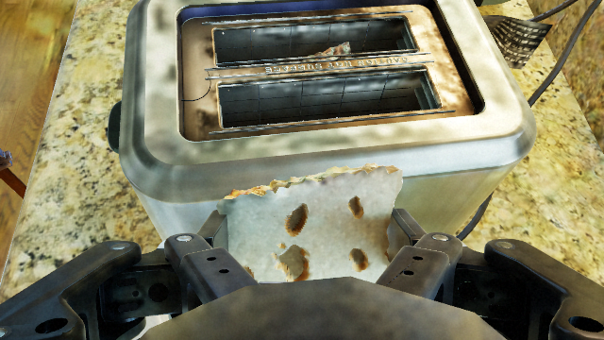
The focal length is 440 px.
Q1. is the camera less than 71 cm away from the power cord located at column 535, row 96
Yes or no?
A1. Yes

